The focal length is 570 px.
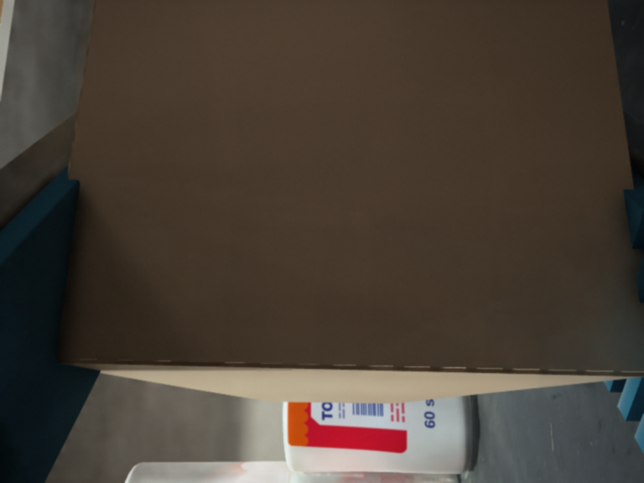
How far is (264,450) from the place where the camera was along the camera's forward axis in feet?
3.408

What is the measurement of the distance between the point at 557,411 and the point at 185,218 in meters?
0.364

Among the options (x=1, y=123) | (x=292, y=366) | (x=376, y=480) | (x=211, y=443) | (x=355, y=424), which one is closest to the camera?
(x=292, y=366)

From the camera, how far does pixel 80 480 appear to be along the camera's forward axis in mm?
1031

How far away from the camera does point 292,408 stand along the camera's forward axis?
1.859 feet

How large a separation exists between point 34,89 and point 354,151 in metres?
1.148

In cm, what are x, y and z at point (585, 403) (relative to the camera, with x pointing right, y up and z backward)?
(14.9, -9.2, -32.4)

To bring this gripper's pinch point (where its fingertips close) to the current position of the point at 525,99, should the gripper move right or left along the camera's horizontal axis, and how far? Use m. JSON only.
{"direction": "right", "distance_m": 0.019}

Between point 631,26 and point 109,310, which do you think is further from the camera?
point 631,26

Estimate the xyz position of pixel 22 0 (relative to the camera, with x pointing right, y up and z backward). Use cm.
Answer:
(-52.3, 42.1, -100.2)

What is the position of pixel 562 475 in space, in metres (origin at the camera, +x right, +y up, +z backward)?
(0.149, -0.145, -0.357)

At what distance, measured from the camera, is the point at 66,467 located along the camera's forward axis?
40.78 inches

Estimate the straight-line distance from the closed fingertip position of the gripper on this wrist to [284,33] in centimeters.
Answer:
2.6

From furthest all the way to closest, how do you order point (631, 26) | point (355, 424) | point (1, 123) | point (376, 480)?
point (1, 123) → point (376, 480) → point (355, 424) → point (631, 26)

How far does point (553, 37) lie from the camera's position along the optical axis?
0.212ft

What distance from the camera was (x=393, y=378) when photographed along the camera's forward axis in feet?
0.221

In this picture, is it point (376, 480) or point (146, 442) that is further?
point (146, 442)

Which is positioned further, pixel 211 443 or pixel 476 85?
pixel 211 443

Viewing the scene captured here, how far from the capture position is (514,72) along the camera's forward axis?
63 mm

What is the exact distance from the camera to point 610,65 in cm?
6.3

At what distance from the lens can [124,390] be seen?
1.065 meters

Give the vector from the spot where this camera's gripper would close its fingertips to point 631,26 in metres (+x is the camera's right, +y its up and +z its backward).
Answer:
(0.145, 0.094, -0.189)

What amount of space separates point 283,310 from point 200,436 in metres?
1.071

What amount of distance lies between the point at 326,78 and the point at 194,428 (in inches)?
42.30

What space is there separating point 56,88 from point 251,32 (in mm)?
1214

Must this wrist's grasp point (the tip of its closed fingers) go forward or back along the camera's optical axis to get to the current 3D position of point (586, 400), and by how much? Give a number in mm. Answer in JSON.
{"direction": "forward", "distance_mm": 237}

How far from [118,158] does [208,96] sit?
1.2cm
